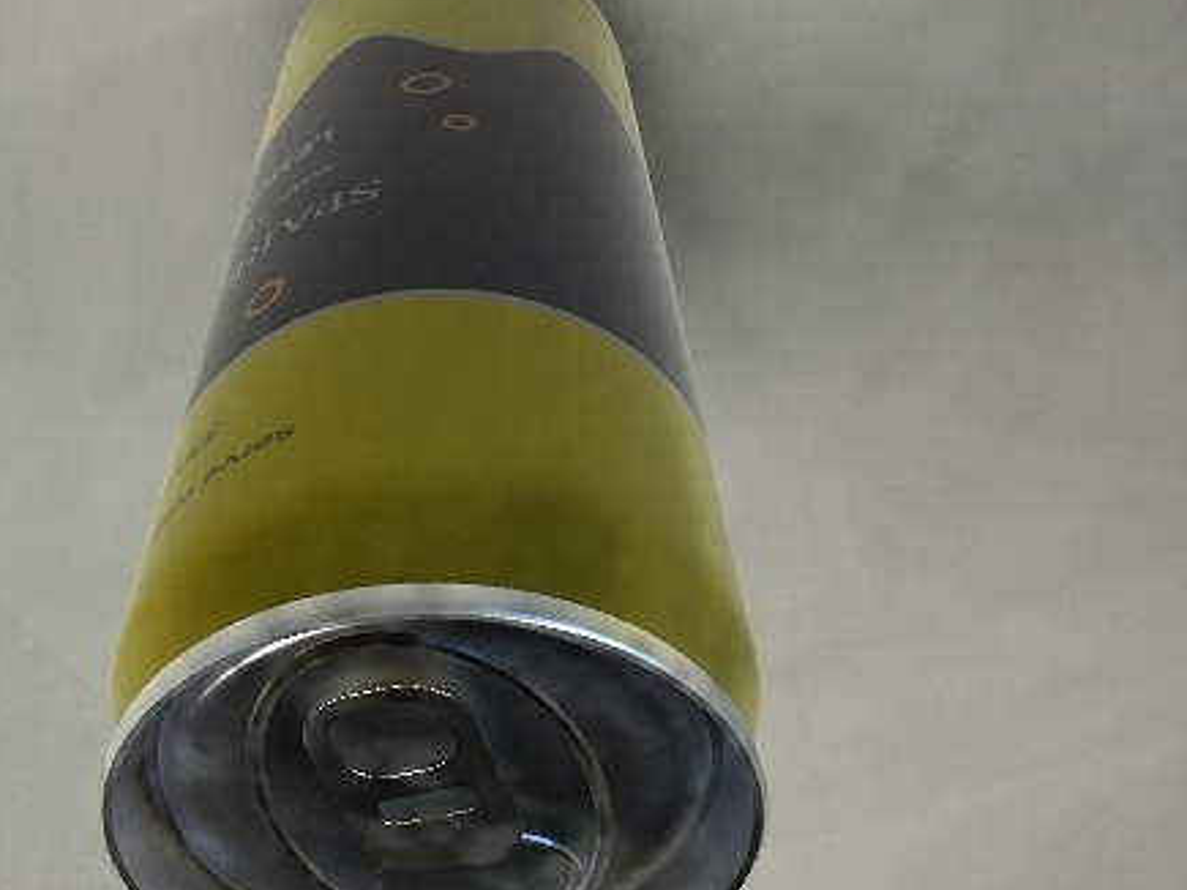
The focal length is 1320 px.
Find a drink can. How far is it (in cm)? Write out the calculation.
Position in the image: (470, 288)
Edges: (167, 475), (717, 475)
Size in the image = 717 - 167 = 550 px
Real size ≈ 4.8 cm
Distance = focal length × real size / size in the image = 1320 × 4.8 / 550 = 11.5 cm
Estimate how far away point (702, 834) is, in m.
0.12
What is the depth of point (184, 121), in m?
0.22
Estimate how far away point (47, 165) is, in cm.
22.7
